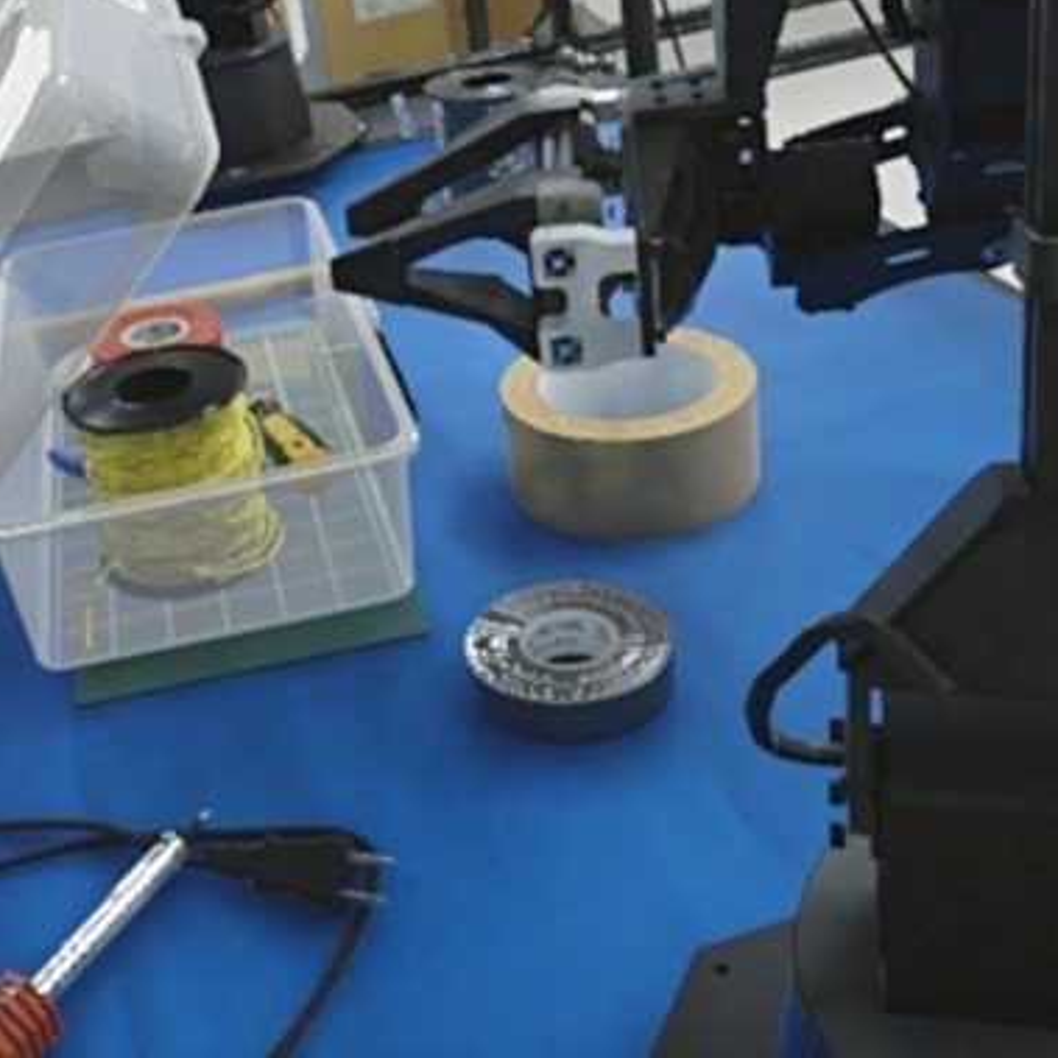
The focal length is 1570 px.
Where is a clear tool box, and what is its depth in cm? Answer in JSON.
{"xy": [76, 124], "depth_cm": 53.7}
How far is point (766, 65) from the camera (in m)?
0.498
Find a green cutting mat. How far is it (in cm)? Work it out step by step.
Position in the image: (358, 635)
Opposite edges: (75, 698), (420, 605)
Span in the image = sqrt((420 - 75)**2 + (698 - 605)**2) = 357 px
Physical span ~ 14.4 cm
Distance from the camera = focal length * physical span / span in the image = 1570 * 14.4 / 357 = 63.3 cm
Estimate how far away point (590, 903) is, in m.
0.489
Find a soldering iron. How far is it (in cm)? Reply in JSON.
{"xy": [1, 1009], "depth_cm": 45.6}
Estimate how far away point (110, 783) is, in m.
0.576
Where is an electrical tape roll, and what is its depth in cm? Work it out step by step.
Position in the image: (618, 668)
Opposite edges: (466, 662), (675, 662)
Span in the image = 675 - 466 = 209 px
Physical span ~ 7.5 cm
Distance from the camera = focal length * physical span / span in the image = 1570 * 7.5 / 209 = 56.3 cm
